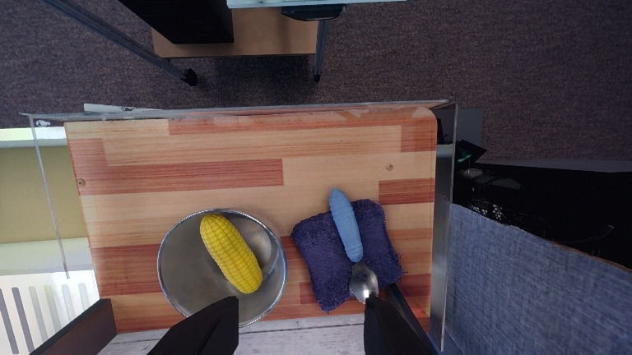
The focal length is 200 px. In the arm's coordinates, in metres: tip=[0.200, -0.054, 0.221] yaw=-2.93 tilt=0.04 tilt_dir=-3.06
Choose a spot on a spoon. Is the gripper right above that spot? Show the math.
Spoon: pixel (340, 200)
Going straight down, the gripper lands at: (303, 212)
Gap right in the image ≈ 0.039 m
Gap up in the image ≈ 0.017 m
Image right, in the arm's axes = (cos(yaw), sin(yaw)) = (cos(-2.93), sin(-2.93)) = (-0.978, -0.210)
Image up, in the arm's axes = (-sin(yaw), cos(yaw)) = (0.210, -0.978)
Move = gap right × image right + gap up × image up = 0.039 × (-0.978, -0.210) + 0.017 × (0.210, -0.978) = (-0.035, -0.025) m
Target = tip + move = (0.200, -0.054) + (-0.035, -0.025) = (0.165, -0.079) m
Length of the move = √((-0.035)² + (-0.025)²) = 0.043 m
Lined up (within 0.02 m)? 0.043 ≥ 0.02, so no
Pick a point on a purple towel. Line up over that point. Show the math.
Purple towel: pixel (324, 249)
Going straight down, the gripper lands at: (303, 212)
Gap right in the image ≈ 0.023 m
Gap up in the image ≈ -0.039 m
Image right, in the arm's axes = (cos(yaw), sin(yaw)) = (cos(-2.93), sin(-2.93)) = (-0.978, -0.210)
Image up, in the arm's axes = (-sin(yaw), cos(yaw)) = (0.210, -0.978)
Move = gap right × image right + gap up × image up = 0.023 × (-0.978, -0.210) + (-0.039) × (0.210, -0.978) = (-0.031, 0.033) m
Target = tip + move = (0.200, -0.054) + (-0.031, 0.033) = (0.169, -0.021) m
Length of the move = √((-0.031)² + 0.033²) = 0.045 m
Lined up before the move (within 0.02 m)? 0.045 ≥ 0.02, so no
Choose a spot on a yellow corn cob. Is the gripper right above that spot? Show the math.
Yellow corn cob: pixel (234, 259)
Going straight down, the gripper lands at: (303, 212)
Gap right in the image ≈ -0.064 m
Gap up in the image ≈ -0.033 m
Image right, in the arm's axes = (cos(yaw), sin(yaw)) = (cos(-2.93), sin(-2.93)) = (-0.978, -0.210)
Image up, in the arm's axes = (-sin(yaw), cos(yaw)) = (0.210, -0.978)
Move = gap right × image right + gap up × image up = -0.064 × (-0.978, -0.210) + (-0.033) × (0.210, -0.978) = (0.056, 0.046) m
Target = tip + move = (0.200, -0.054) + (0.056, 0.046) = (0.256, -0.008) m
Length of the move = √(0.056² + 0.046²) = 0.072 m
Lined up (within 0.02 m)? 0.072 ≥ 0.02, so no
